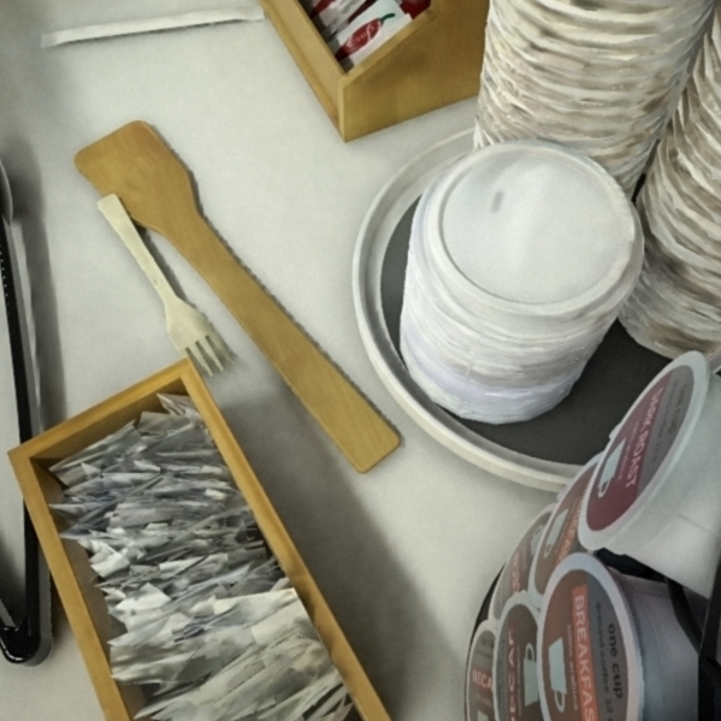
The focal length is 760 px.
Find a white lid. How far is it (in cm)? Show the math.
Position in the image: (515, 208)
Edges: (410, 241), (643, 241)
Span in the image = 643 - 410 = 233 px
Real span: about 9.4 cm
Distance from the camera = focal length * real span / span in the image = 760 * 9.4 / 233 = 30.7 cm
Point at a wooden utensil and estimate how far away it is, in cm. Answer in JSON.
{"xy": [136, 167], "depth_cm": 49.5}
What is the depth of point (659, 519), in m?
0.15
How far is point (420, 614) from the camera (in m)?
0.34
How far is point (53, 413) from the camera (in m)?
0.41
